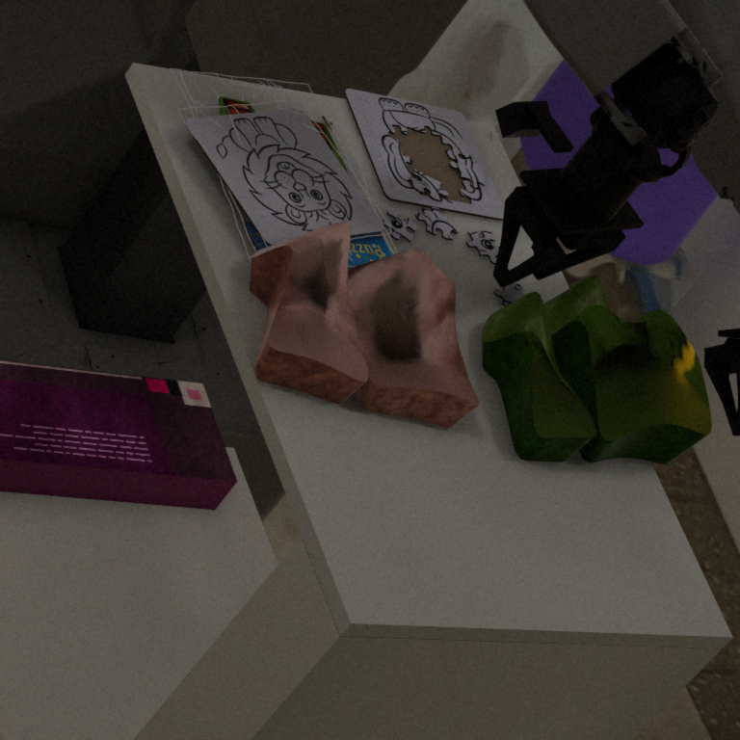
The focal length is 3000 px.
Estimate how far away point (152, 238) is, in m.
3.218
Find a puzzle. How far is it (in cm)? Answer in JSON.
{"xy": [282, 173], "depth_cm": 243.1}
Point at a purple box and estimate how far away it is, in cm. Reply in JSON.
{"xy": [139, 426], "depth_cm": 281.9}
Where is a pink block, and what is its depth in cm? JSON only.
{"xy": [392, 286], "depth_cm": 238.9}
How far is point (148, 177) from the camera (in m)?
3.222
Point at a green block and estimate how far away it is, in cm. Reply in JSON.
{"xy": [551, 401], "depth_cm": 239.4}
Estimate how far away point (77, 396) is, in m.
2.799
